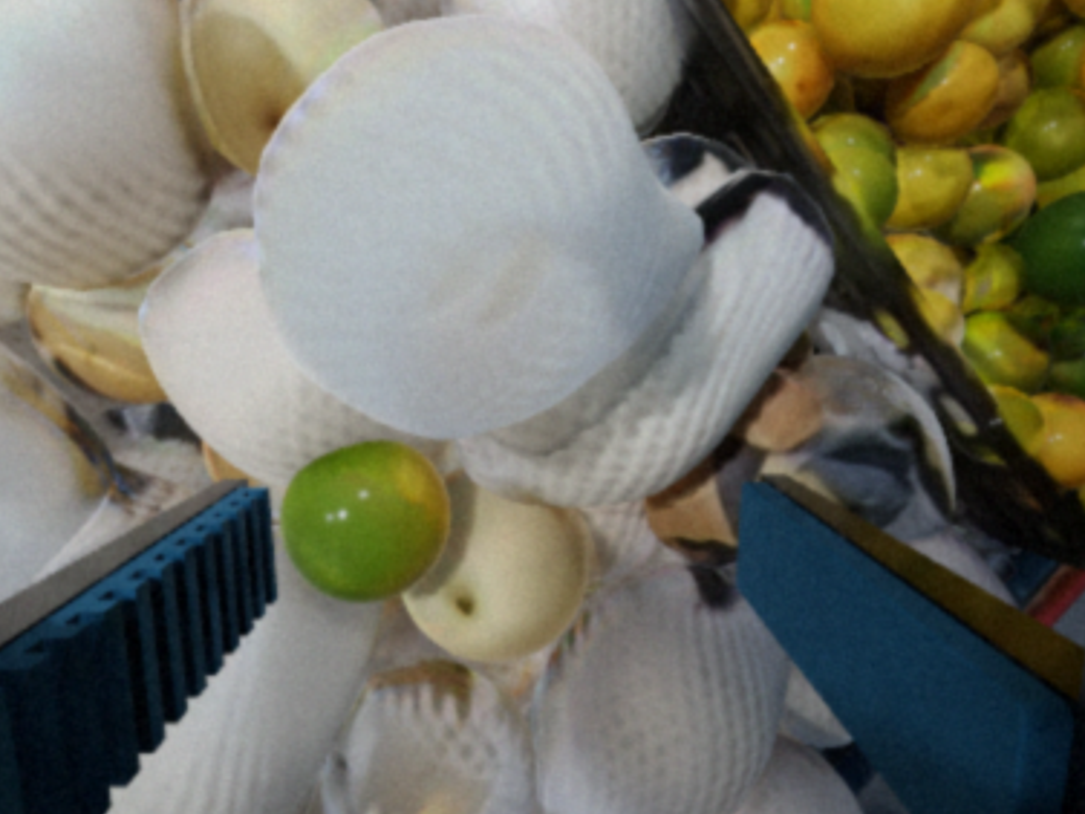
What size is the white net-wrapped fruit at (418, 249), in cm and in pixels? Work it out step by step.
Actual size ≈ 8.8 cm
Opposite edges: (280, 342), (626, 111)
Size in pixels = √((626 − 280)² + (342 − 111)²) = 416 px
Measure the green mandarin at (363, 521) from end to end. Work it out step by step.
Actual size ≈ 5.4 cm
Opposite edges: (279, 521), (450, 521)
Size in pixels = 450 − 279 = 171 px
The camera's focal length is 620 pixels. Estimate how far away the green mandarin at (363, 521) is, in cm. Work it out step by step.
Depth = focal length × actual size / size in pixels = 620 × 5.4 / 171 = 19.6 cm
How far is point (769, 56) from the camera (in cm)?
26.2
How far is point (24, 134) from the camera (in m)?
0.16
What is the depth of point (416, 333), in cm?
12.7
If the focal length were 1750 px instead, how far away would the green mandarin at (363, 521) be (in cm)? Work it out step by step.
Depth = focal length × actual size / size in pixels = 1750 × 5.4 / 171 = 55.3 cm
